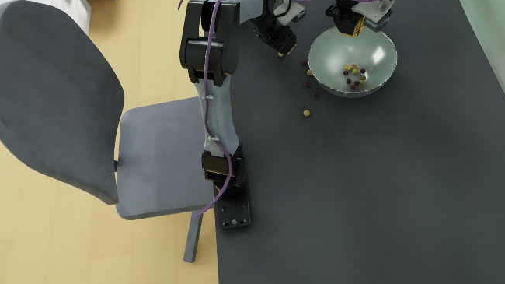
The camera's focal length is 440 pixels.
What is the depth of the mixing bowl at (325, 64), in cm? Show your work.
Physical size ≈ 21.1 cm
Opposite edges: (308, 63), (396, 60)
Apparent size = √((396 − 308)² + (63 − 60)²) = 88 px
Distance from the camera = focal length × physical size / apparent size = 440 × 21.1 / 88 = 105.5 cm
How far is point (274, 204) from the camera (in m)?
1.02
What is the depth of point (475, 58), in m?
1.10
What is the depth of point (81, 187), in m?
1.13
